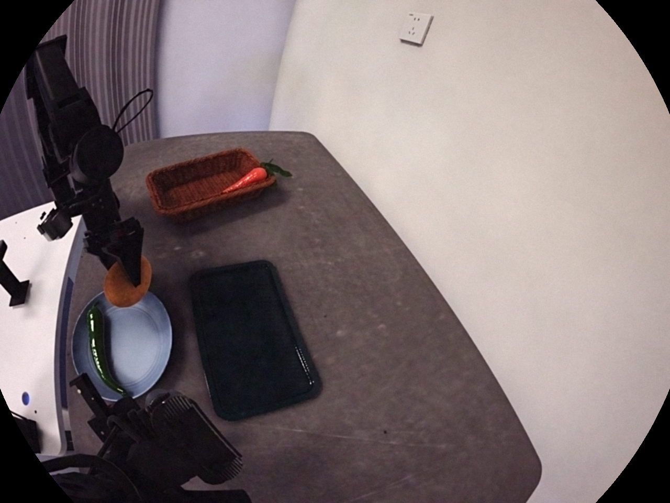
1. How far is the red carrot @ x=261, y=172 to the green chili pepper @ x=97, y=316? In centimeters, please. Round it. Number only.
45
2. How far away does the brown wicker basket @ x=194, y=206 sit from the point where this was shot? In centimeters, please. Round it. Number only.
44
3. Straight-line distance, the brown wicker basket @ x=194, y=206 to the point at x=554, y=405? In centimeters, please. Round it. Number only.
82
4. Depth of the green chili pepper @ x=97, y=316 from the viewer? In centimeters, please. Round it. Number only.
26
5. Say the depth of the point at x=462, y=283. In centimeters, please. Round it. Number only.
49
6. Q: distance between the dark teal tray @ x=252, y=351 and the point at x=431, y=53? In centimeters, please. Round it. Number only.
70
7. Give the depth of the dark teal tray @ x=252, y=351 relative to the camera. In centimeters, please. Round it. Number only.
35
8. How far back is the point at x=368, y=393 relative to the point at x=296, y=436, as seen by the camera? In centimeters, please. Round it. Number only.
7
